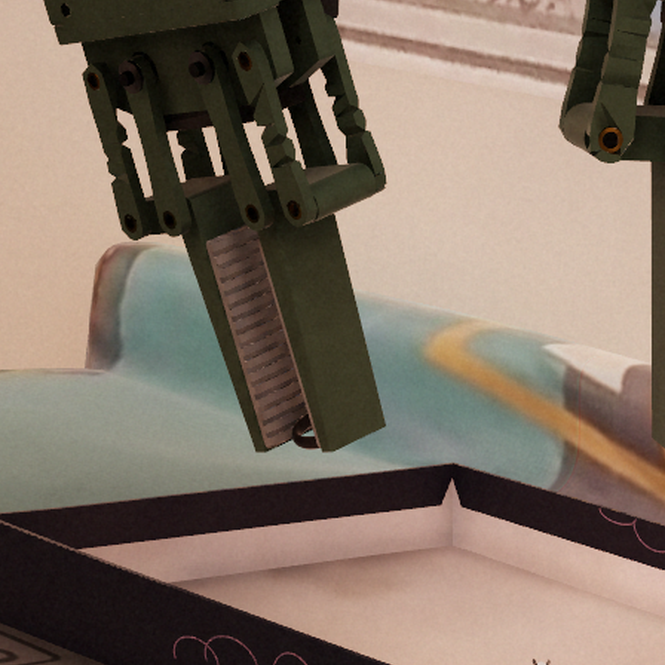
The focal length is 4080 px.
1. How far does the point at (264, 334) lie from the point of view of this shot, in metres? Tell me briefly.
Seen from the camera, the point at (264, 334) lies at a depth of 1.25m.
2. Say the depth of the point at (125, 202). Report lengths in metres. Tell me briefly.
Seen from the camera, the point at (125, 202) lies at a depth of 1.26m.
3. how far away is the point at (613, 640) from the camera in this shot
Report lengths in metres. Tell me briefly.
The point at (613, 640) appears at a camera distance of 1.25m.
4. What's the straight distance from the point at (336, 54) over to the point at (613, 640), in metres? Tell me briefly.
The point at (613, 640) lies at a distance from the point at (336, 54) of about 0.20m.
